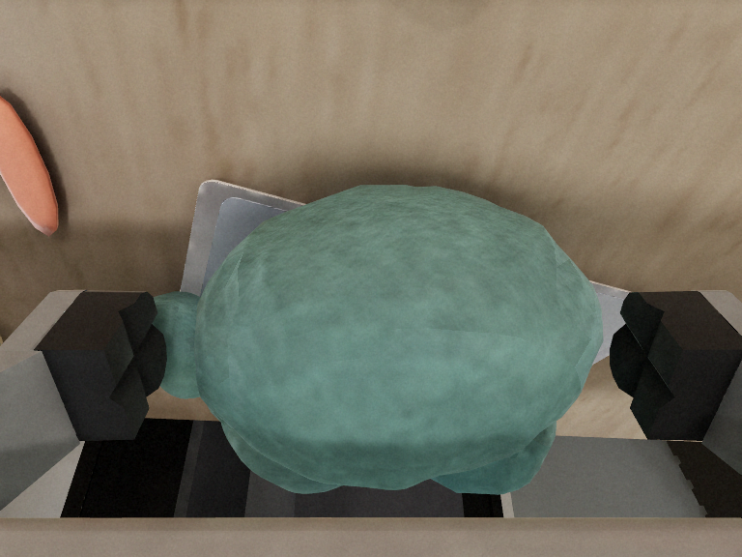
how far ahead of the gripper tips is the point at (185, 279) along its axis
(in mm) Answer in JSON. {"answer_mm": 28}
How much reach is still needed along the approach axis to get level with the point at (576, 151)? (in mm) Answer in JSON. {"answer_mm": 18}
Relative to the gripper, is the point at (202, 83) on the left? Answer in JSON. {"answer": true}
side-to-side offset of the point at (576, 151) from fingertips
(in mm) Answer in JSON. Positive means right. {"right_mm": 33}
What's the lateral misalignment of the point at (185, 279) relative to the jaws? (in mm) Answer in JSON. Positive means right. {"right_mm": -45}
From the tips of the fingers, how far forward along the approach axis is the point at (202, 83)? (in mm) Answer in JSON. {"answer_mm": 13}
